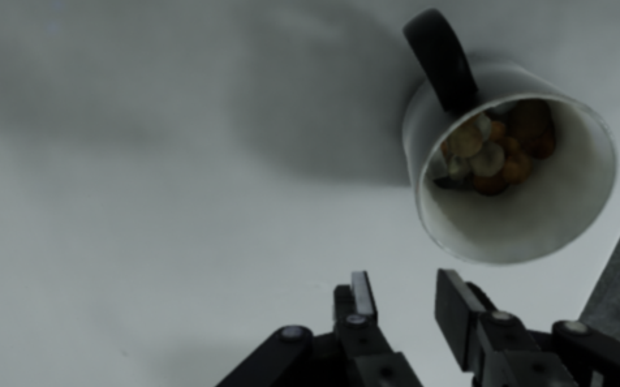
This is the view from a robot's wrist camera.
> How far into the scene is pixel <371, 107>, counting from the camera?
Approx. 26.9 centimetres
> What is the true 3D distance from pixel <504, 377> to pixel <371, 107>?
Approx. 20.3 centimetres
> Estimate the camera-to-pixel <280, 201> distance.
Approx. 30.9 centimetres
